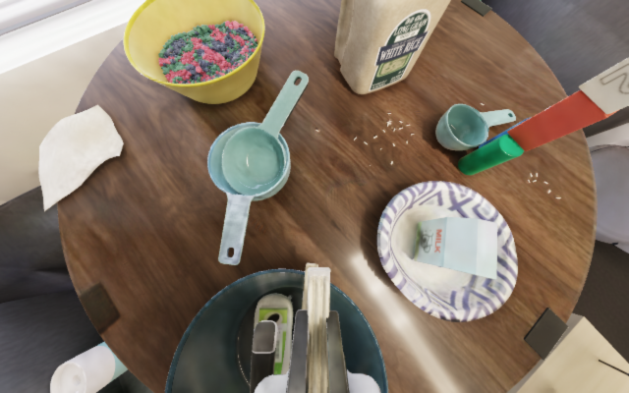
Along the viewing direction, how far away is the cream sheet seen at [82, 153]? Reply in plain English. 25.7 cm or so.
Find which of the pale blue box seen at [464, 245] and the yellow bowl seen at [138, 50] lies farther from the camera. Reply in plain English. The yellow bowl is deeper.
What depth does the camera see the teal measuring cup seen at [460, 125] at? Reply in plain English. 27.0 cm or so.
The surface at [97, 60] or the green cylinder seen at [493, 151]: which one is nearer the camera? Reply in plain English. I'd say the green cylinder seen at [493, 151].
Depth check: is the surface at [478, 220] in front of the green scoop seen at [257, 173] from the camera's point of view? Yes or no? yes
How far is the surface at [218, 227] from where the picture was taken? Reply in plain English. It's 24.0 cm away.
